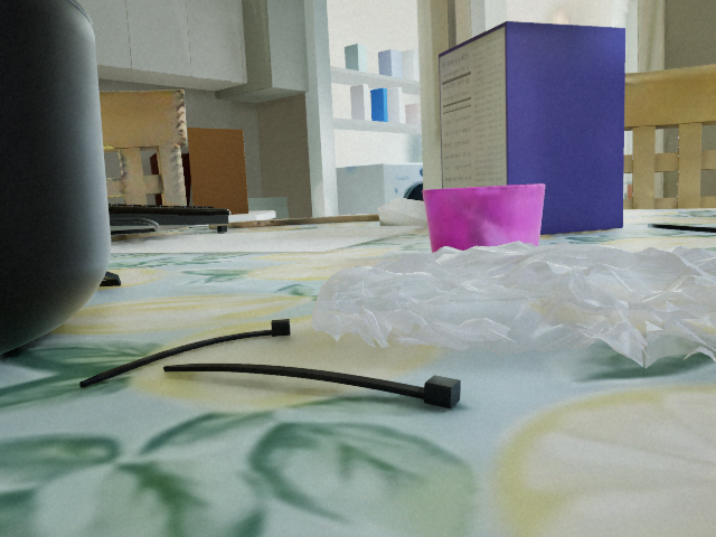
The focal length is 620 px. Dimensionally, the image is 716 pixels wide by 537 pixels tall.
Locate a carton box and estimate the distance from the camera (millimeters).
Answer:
(489,120), 417 millimeters

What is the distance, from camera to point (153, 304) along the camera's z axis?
0.218 metres

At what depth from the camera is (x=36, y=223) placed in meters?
0.136

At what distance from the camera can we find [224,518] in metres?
0.070

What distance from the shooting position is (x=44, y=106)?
0.138 metres

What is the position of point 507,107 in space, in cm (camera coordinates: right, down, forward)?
(9.6, -10.3, 39.7)

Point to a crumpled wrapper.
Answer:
[397,302]

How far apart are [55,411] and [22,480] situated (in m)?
0.029

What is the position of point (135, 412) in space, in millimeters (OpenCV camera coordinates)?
(-38, 25, 107)

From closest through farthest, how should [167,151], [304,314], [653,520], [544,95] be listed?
[653,520] < [304,314] < [544,95] < [167,151]

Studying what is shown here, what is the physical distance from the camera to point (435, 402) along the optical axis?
10.1 centimetres

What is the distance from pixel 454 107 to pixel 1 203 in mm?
378

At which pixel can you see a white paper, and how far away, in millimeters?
[294,241], 460 millimeters

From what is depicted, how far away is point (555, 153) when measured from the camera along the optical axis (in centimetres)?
41.3

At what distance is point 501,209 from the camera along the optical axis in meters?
0.274

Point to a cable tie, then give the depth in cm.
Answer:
[443,395], 10.0 cm

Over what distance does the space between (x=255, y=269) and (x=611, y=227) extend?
26.3 centimetres

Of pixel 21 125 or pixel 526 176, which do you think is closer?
pixel 21 125

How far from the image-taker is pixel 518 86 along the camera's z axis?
39.8 cm

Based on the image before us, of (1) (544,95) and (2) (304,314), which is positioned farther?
(1) (544,95)

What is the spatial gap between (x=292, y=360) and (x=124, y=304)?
0.361 feet
